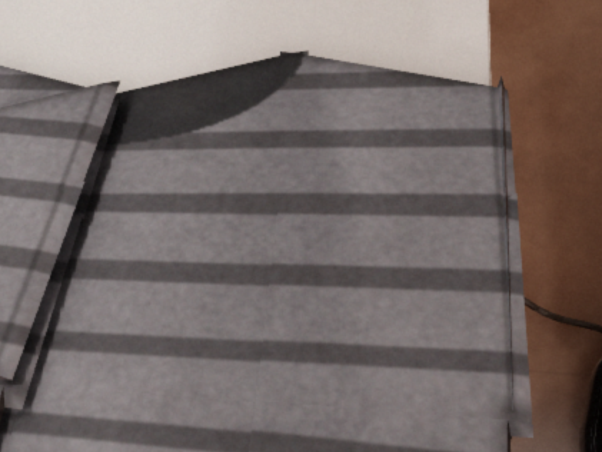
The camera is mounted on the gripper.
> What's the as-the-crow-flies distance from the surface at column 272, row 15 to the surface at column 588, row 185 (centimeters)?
91.1
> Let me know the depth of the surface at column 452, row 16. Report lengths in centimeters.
26.5
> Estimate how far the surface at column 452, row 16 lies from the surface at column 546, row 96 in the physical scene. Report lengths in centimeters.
96.4
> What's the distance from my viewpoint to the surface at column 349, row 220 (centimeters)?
22.2
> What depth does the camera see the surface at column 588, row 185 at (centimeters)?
106.2
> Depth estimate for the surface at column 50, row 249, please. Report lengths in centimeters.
22.2
